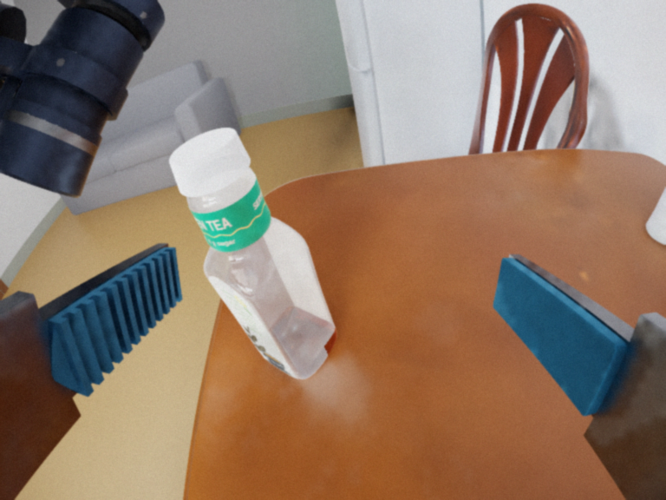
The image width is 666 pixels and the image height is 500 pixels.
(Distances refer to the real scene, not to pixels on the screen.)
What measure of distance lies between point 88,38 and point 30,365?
7.20 inches

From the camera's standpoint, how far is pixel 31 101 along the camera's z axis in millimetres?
109

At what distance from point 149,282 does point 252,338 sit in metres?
0.20

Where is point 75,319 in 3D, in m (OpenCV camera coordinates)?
(-0.046, 0.012, 0.044)

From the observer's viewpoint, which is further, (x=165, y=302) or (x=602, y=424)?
(x=165, y=302)

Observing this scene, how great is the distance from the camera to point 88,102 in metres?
0.14

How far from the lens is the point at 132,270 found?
6.6 cm

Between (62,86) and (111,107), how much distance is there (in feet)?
0.12

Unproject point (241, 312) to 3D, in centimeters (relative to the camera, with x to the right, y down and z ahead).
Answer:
(-6.2, 4.2, 21.3)

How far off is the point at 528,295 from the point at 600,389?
32mm

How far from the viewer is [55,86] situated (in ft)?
0.38

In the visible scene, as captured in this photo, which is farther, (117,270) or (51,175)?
(51,175)

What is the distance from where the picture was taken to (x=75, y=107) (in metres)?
0.13

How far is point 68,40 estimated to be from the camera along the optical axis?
4.36 inches

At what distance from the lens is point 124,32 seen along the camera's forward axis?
134 millimetres

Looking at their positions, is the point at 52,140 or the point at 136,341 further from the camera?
the point at 52,140

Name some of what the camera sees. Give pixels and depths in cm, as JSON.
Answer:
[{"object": "clear bottle", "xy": [257, 255], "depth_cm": 18.2}]

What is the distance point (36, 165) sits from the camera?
0.12 metres
